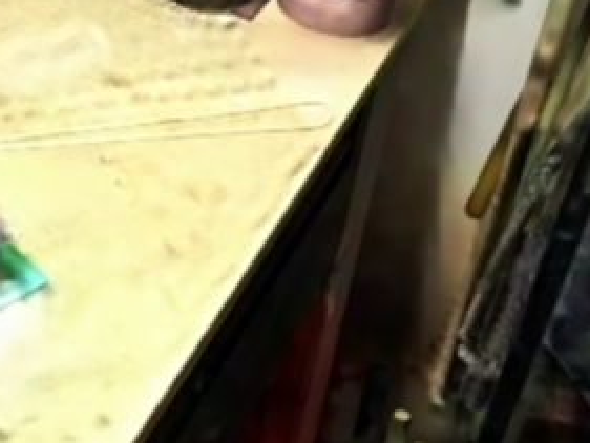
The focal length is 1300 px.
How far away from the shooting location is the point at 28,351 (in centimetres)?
81.8

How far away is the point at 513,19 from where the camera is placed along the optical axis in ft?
5.073

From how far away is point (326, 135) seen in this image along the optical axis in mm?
1067

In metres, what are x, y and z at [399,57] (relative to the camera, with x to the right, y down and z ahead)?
(0.108, -0.167, 1.338)

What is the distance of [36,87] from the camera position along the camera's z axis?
41.70 inches

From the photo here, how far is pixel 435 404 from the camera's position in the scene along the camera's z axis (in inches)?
74.65

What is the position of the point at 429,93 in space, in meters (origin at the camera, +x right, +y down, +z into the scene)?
(0.168, -0.160, 1.635)

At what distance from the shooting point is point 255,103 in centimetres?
108.9

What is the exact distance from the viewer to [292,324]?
1.199 metres

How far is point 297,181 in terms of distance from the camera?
39.72 inches

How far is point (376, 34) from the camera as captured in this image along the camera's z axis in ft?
3.993

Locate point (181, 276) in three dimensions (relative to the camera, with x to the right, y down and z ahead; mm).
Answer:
(-78, 38, 899)
